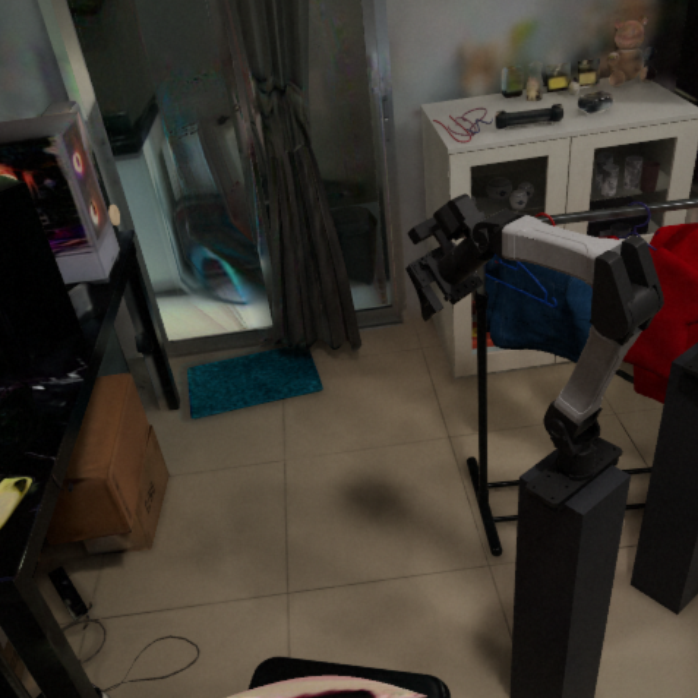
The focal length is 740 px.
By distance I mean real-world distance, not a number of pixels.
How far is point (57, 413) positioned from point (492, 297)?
115.8cm

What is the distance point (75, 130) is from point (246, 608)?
1460 millimetres

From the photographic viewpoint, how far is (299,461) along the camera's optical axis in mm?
2593

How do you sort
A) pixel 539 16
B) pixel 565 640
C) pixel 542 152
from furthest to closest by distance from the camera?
pixel 539 16 → pixel 542 152 → pixel 565 640

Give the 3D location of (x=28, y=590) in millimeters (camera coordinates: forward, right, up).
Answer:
(1377, -616, -465)

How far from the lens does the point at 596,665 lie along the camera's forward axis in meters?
1.639

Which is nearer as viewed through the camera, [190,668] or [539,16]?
[190,668]

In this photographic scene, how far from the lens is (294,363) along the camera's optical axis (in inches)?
121.04

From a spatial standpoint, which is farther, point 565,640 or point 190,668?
point 190,668

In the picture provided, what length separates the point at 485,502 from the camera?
7.471ft

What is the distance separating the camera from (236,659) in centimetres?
193.8

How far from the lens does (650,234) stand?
2.626 m

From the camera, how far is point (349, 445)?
103.86 inches

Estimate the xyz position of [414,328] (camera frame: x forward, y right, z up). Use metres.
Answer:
(3.256, 0.287, 0.083)

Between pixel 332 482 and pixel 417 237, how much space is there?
4.364 feet

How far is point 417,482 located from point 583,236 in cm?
145.8

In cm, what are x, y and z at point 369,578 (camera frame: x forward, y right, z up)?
(212.2, 6.0, -67.6)

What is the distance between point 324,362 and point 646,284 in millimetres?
2098

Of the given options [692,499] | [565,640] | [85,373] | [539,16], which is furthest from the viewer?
[539,16]

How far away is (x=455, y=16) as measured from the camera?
2685mm

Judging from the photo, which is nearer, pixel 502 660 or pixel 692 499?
pixel 692 499

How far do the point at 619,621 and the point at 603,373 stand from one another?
1.066m

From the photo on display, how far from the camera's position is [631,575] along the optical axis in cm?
203.8
